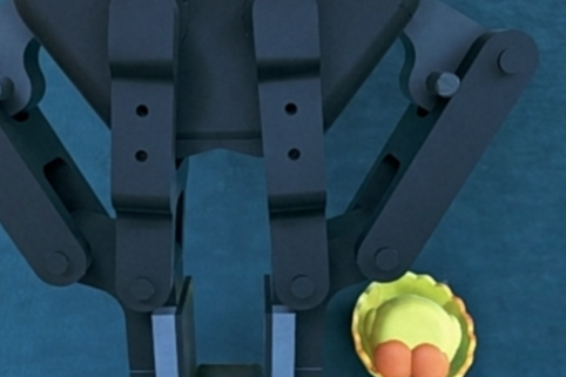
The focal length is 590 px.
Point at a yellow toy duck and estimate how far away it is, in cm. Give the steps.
Pixel: (416, 331)
Opposite edges: (364, 334), (459, 345)
Size in pixels = √((459 − 364)² + (345 − 334)²) = 96 px
True size ≈ 3.4 cm
Distance from the camera = focal length × true size / size in pixels = 590 × 3.4 / 96 = 20.9 cm
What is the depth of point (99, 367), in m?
0.231
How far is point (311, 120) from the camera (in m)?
0.115
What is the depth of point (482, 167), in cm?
28.2
